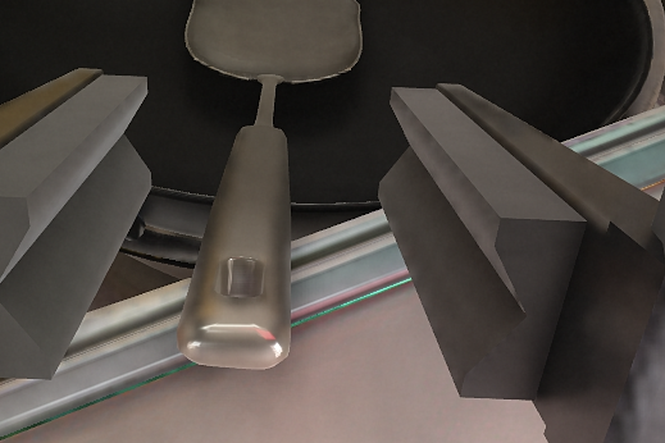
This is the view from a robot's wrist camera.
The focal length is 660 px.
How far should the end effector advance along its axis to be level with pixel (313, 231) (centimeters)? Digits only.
8.2
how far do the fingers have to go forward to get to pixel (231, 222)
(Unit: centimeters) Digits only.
2.3
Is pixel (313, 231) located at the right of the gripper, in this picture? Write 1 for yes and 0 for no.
1
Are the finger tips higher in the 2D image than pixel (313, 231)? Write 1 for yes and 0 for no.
1
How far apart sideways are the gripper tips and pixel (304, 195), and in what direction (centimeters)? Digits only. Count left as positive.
-1.6
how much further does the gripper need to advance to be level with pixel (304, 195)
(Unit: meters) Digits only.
0.177
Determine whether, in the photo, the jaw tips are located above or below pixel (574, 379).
above
